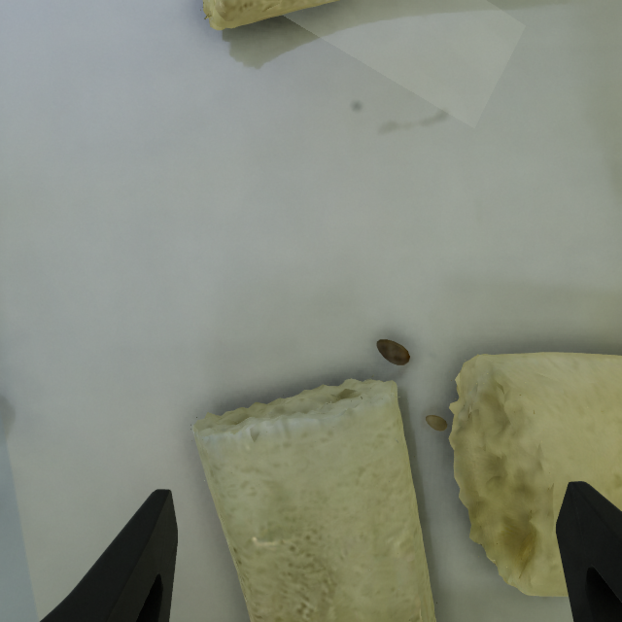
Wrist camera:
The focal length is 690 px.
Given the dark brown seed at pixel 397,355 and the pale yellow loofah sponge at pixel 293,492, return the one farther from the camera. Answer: The dark brown seed.
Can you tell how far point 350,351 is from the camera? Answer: 9 in.
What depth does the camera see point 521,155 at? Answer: 9 in.
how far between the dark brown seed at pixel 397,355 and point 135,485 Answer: 4 in.
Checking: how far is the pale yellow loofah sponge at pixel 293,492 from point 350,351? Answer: 2 in.
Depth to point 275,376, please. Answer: 9 in.
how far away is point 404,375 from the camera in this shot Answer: 9 in.
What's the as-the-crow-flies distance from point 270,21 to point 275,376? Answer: 5 in.
